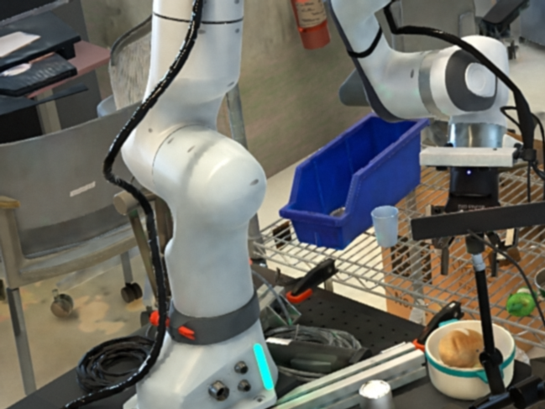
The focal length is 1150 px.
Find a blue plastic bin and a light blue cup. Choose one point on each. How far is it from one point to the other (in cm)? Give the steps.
Blue plastic bin: pixel (388, 154), depth ≈ 218.6 cm
Light blue cup: pixel (385, 238), depth ≈ 212.0 cm
Offset in the image plane ≈ 16.0 cm
Depth offset = 218.6 - 212.0 = 6.6 cm
Straight-line distance = √(offset in the image plane² + depth offset²) = √(16.0² + 6.6²) = 17.3 cm
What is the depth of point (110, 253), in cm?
282.8
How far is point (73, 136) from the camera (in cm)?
261.1
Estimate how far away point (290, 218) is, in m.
2.139
